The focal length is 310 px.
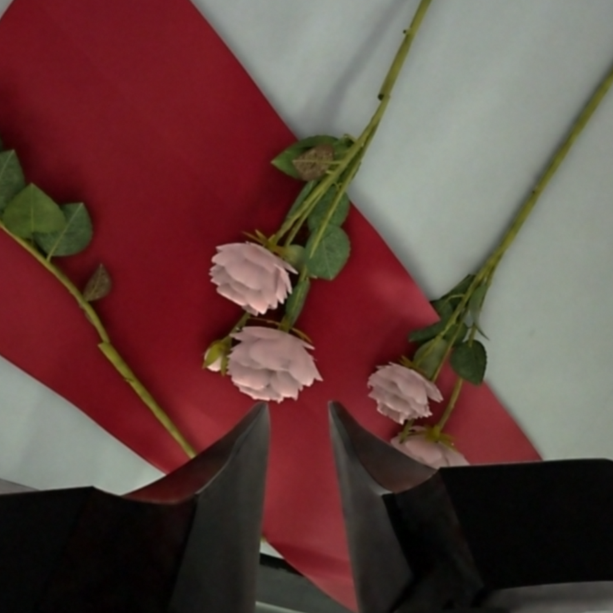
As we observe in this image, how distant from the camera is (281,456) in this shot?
282mm

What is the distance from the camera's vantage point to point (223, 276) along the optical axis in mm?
181

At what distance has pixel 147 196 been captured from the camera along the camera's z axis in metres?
0.21

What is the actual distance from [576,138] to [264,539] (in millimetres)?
424

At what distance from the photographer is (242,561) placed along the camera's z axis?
8.5 centimetres

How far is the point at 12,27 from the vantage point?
18.0 cm

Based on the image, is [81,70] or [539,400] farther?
[539,400]

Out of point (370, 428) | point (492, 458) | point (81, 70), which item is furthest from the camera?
point (492, 458)

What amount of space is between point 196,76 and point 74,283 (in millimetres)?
160

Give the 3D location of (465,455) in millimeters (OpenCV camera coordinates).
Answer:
(154, 144, 303)

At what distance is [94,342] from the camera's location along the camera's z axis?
235 mm

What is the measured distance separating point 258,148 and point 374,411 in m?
0.23

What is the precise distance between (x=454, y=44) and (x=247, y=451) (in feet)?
0.87

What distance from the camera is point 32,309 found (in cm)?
22.4

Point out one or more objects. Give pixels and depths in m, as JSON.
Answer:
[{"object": "pink flower", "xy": [256, 268], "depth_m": 0.181}]

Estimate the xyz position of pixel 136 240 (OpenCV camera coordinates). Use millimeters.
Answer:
(-119, -45, 220)

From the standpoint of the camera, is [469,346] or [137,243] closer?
[137,243]

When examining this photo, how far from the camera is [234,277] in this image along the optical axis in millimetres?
175
